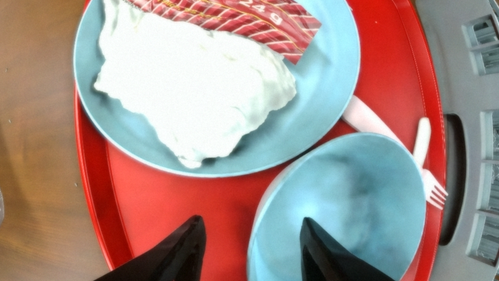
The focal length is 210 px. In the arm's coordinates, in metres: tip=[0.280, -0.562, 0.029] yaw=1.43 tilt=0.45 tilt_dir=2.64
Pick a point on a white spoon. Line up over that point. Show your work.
White spoon: pixel (421, 147)
Where the gripper would land: (242, 207)
Gap right in the picture ~ 0.159 m
Gap up in the picture ~ 0.044 m
Picture right, in the arm's axes = (cos(yaw), sin(yaw)) = (cos(1.43), sin(1.43)) = (0.140, 0.990)
Picture up, in the arm's axes = (-sin(yaw), cos(yaw)) = (-0.990, 0.140)
Move = gap right * picture right + gap up * picture up = 0.159 * (0.140, 0.990) + 0.044 * (-0.990, 0.140) = (-0.021, 0.164) m
New position = tip + move = (0.280, -0.562) + (-0.021, 0.164) = (0.259, -0.398) m
Length of the move = sqrt((-0.021)**2 + 0.164**2) = 0.165 m
Lined up before the move (within 0.02 m)? 0.165 >= 0.02, so no
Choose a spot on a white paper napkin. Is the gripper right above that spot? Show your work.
White paper napkin: pixel (205, 74)
Where the gripper would land: (242, 207)
Gap right in the picture ~ -0.025 m
Gap up in the picture ~ 0.073 m
Picture right, in the arm's axes = (cos(yaw), sin(yaw)) = (cos(1.43), sin(1.43)) = (0.140, 0.990)
Picture up, in the arm's axes = (-sin(yaw), cos(yaw)) = (-0.990, 0.140)
Move = gap right * picture right + gap up * picture up = -0.025 * (0.140, 0.990) + 0.073 * (-0.990, 0.140) = (-0.076, -0.015) m
New position = tip + move = (0.280, -0.562) + (-0.076, -0.015) = (0.204, -0.577) m
Length of the move = sqrt((-0.076)**2 + (-0.015)**2) = 0.077 m
Lined up (within 0.02 m)? 0.077 >= 0.02, so no
